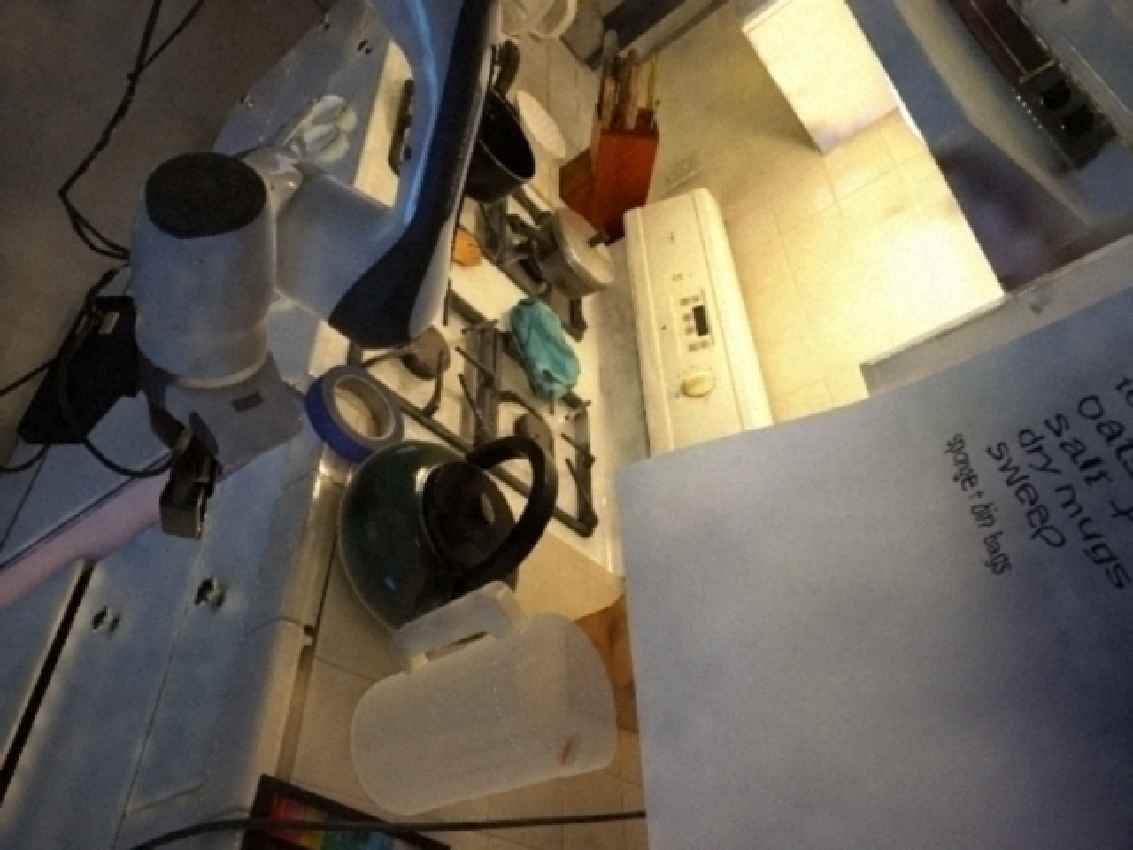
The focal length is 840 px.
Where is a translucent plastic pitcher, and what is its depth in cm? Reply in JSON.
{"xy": [468, 730], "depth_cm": 64.5}
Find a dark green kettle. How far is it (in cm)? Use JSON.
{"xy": [370, 516], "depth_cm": 76.5}
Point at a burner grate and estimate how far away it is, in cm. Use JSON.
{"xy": [480, 420], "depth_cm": 107.1}
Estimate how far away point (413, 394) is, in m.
1.07
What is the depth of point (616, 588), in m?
1.19
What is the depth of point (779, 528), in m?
0.78
